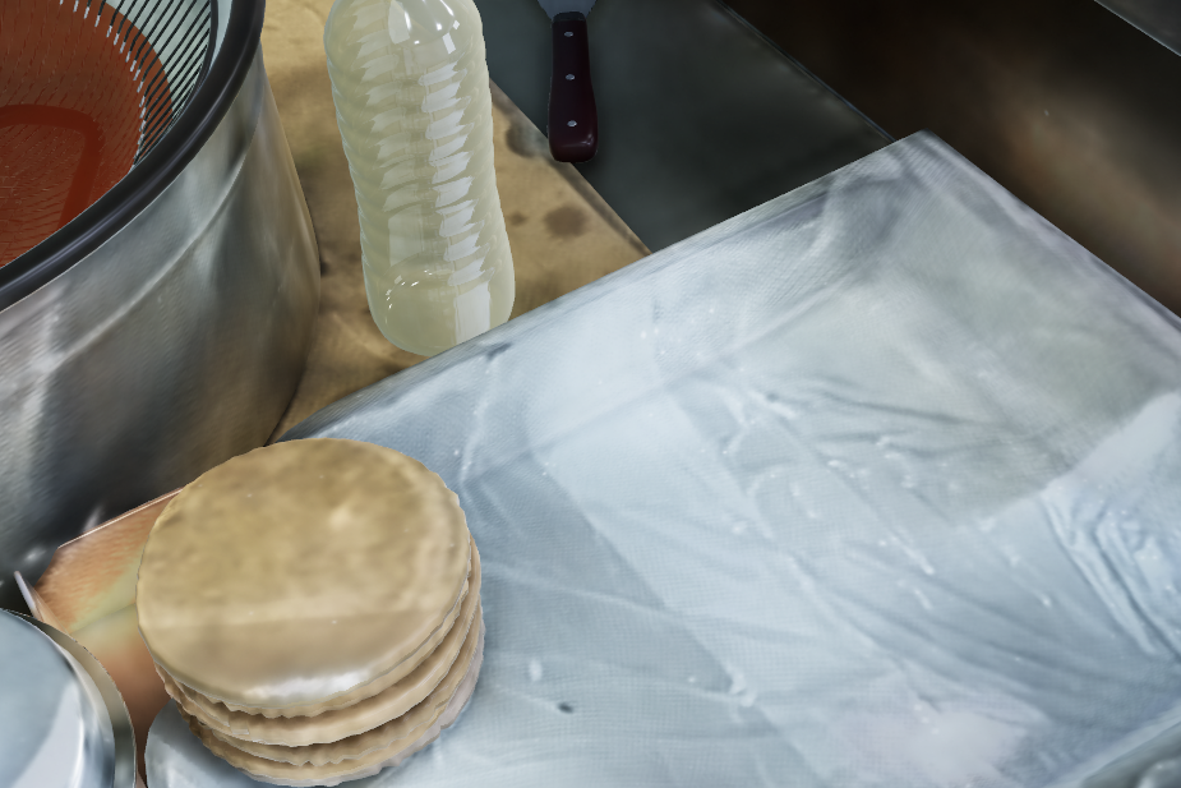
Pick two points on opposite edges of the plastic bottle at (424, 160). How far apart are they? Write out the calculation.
Physical size: about 5.7 cm
Edges: (350, 171), (493, 151)
Size in pixels = sqrt((493 - 350)^2 + (171 - 151)^2) = 144 px
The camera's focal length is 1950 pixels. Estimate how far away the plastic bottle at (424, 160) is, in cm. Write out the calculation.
Distance from the camera = focal length * physical size / size in pixels = 1950 * 5.7 / 144 = 77.2 cm
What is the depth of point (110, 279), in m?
0.682
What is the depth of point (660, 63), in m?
0.969
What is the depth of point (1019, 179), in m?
0.830
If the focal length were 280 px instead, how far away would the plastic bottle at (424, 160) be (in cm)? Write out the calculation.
Distance from the camera = focal length * physical size / size in pixels = 280 * 5.7 / 144 = 11.1 cm
